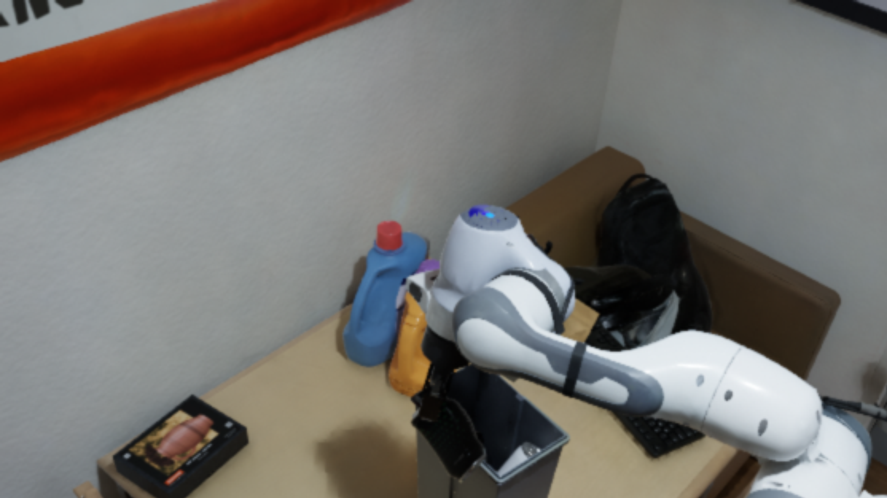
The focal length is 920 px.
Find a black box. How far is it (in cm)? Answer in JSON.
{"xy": [182, 436], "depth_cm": 174.8}
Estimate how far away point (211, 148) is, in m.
1.620
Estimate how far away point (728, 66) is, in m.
2.388
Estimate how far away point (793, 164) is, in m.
2.400
